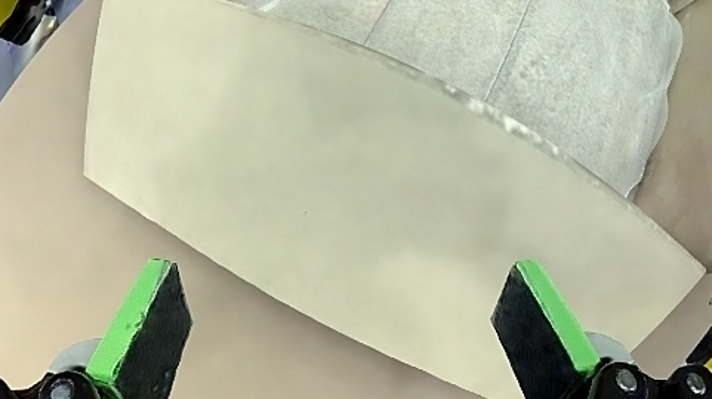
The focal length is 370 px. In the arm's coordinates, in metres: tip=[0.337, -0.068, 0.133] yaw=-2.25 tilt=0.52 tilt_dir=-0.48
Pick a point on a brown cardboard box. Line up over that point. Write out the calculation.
Brown cardboard box: pixel (437, 215)
Spot straight below the gripper: (352, 243)
Error right in the picture ≈ 0.035 m
Error up in the picture ≈ 0.014 m
Picture right, in the arm's axes = (cos(yaw), sin(yaw)) = (cos(-2.25), sin(-2.25)) = (-0.628, -0.778)
Picture up, in the arm's axes = (-sin(yaw), cos(yaw)) = (0.778, -0.628)
Move = error right · picture right + error up · picture up = 0.035 · (-0.628, -0.778) + 0.014 · (0.778, -0.628) = (-0.011, -0.036) m
Target = tip + move = (0.337, -0.068) + (-0.011, -0.036) = (0.326, -0.104) m
Length of the move = √((-0.011)² + (-0.036)²) = 0.038 m
Lined up to begin with (within 0.02 m)? 0.038 ≥ 0.02, so no
